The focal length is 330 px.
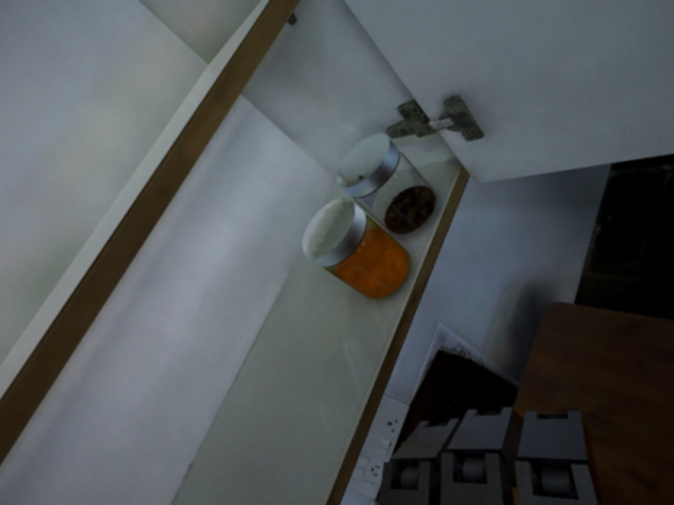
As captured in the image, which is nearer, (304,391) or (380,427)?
(304,391)

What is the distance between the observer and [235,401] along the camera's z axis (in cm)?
52.7

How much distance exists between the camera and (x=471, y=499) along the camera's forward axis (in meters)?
0.173

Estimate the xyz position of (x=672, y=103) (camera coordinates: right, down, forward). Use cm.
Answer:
(27.2, -12.1, 28.5)

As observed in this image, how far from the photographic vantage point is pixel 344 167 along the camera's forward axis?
1.384ft

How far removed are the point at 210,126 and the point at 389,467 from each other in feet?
0.881

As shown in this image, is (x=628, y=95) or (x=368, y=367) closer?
(x=628, y=95)

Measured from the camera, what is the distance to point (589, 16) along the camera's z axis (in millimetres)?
252

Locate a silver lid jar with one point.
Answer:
(380, 275)

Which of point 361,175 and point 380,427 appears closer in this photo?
point 361,175

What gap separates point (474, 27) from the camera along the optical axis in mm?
286

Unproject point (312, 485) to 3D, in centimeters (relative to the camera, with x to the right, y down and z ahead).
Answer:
(-2.8, 25.3, 35.9)

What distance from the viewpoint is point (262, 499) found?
0.394 meters

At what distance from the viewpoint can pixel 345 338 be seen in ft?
1.428

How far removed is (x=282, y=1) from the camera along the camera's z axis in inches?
11.15

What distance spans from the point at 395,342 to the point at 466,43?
12.03 inches

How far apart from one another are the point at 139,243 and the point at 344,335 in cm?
28.4

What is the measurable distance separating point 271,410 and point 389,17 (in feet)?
1.580
